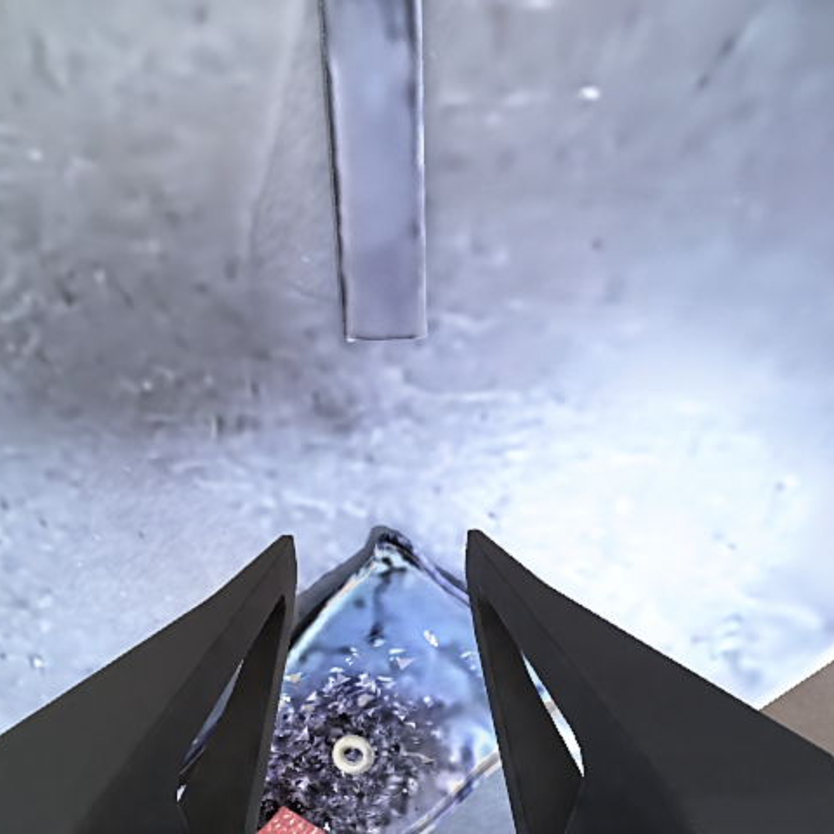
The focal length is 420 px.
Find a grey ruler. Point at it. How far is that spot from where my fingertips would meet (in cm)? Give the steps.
Where the fingertips would meet: at (381, 550), depth ≈ 11.4 cm
Grey ruler: at (391, 37), depth ≈ 11.6 cm
Forward = object depth − fingertip depth = 11.6 − 11.4 = 0.2 cm
Right of the fingertips ≈ 0.3 cm
Down from the fingertips ≈ -14.0 cm
Straight-line distance = √(forward² + right² + down²) = √(0.2² + 0.3² + (-14.0)²) = 14.0 cm
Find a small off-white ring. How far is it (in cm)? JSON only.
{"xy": [350, 768], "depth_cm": 17.4}
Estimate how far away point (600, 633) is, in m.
0.063
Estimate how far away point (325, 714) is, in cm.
17.9
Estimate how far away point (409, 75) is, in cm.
11.9
